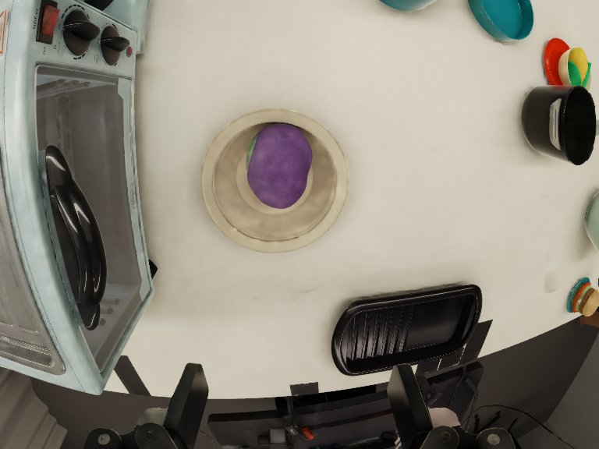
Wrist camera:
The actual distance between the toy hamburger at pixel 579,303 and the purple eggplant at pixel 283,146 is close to 737 mm.
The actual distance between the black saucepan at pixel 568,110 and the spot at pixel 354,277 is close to 441 mm.
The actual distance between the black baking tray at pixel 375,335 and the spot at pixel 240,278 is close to 230 mm.
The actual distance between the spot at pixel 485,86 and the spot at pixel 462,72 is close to 43 mm.
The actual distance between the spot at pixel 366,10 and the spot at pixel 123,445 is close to 414 mm.
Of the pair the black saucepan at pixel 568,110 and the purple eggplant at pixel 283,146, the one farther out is the black saucepan.
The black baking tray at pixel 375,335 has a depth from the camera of 441 mm.
